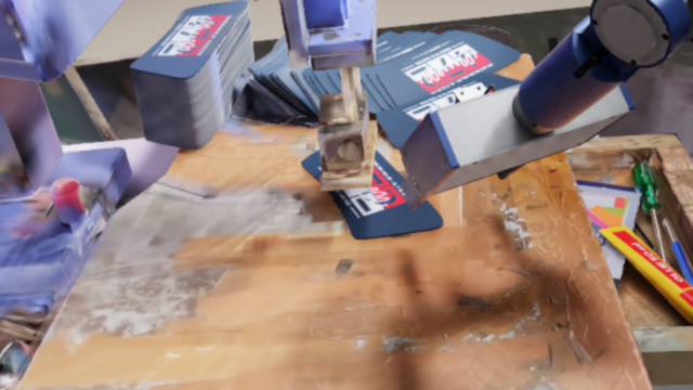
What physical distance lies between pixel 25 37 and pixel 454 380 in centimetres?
44.2

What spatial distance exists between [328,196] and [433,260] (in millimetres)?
160

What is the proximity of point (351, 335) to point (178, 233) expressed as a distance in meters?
0.25

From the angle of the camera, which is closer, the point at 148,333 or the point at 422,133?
the point at 422,133

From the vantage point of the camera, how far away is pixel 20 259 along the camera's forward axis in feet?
2.59

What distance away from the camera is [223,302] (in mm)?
669

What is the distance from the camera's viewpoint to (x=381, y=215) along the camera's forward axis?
75.1 centimetres

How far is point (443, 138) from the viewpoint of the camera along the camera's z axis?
0.52 meters

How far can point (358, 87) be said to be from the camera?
754 millimetres

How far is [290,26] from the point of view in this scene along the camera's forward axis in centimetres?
62.6

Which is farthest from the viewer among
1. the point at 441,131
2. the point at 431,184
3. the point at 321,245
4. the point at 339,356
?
the point at 321,245

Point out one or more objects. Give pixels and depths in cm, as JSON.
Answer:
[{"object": "blue pen", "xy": [678, 246], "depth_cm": 80.8}, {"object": "blue-grey packaging card", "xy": [271, 81], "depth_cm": 95.3}, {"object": "yellow red glue tube", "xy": [680, 287], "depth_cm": 73.0}]

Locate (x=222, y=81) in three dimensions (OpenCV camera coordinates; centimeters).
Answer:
(-15.7, -14.4, 95.3)

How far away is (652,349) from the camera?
66.6cm

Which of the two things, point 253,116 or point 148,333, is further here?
point 253,116

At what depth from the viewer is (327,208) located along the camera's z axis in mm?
777

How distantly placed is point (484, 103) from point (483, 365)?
0.20 meters

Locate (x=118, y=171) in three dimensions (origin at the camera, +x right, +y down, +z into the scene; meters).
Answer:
(-0.289, -0.030, 0.952)
